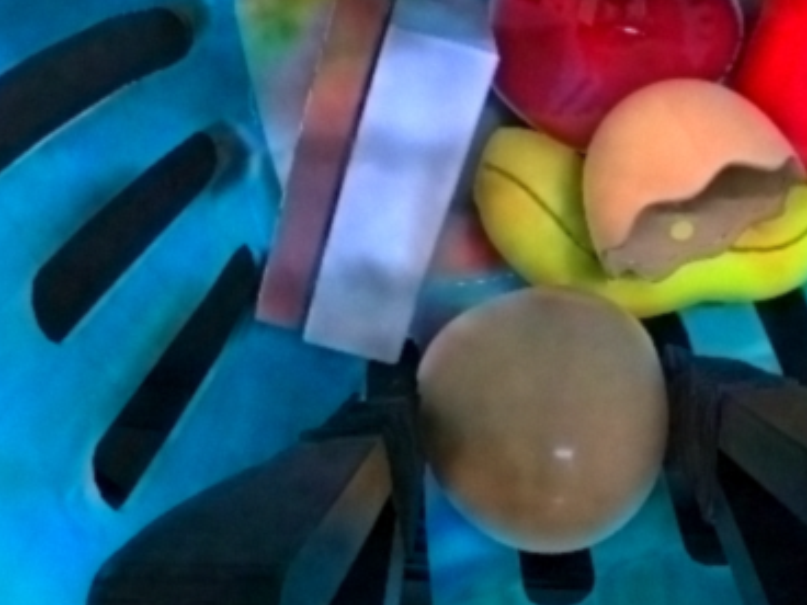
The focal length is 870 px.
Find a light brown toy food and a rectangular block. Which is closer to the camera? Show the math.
Light brown toy food: at (503, 424), depth ~ 12.3 cm
Rectangular block: at (292, 266), depth ~ 17.8 cm
Depths: 12.3 < 17.8
Closer to the camera: light brown toy food
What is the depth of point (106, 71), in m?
0.19
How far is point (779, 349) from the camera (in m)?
0.24
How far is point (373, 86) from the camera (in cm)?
15.6
